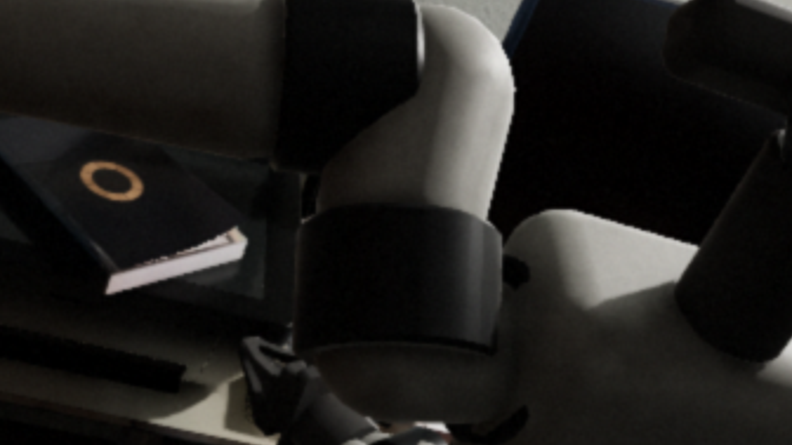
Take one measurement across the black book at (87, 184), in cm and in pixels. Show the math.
Physical span ≈ 22.9 cm
Endpoints: (7, 119), (193, 270)
Span in the image = √((193 - 7)² + (270 - 119)²) = 240 px
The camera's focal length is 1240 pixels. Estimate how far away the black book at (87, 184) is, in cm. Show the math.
Depth = focal length · physical span / span in the image = 1240 · 22.9 / 240 = 118.3 cm
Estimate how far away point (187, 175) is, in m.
1.181
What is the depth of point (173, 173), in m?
1.180
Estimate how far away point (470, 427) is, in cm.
60.6
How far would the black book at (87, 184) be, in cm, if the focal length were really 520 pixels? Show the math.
Depth = focal length · physical span / span in the image = 520 · 22.9 / 240 = 49.6 cm
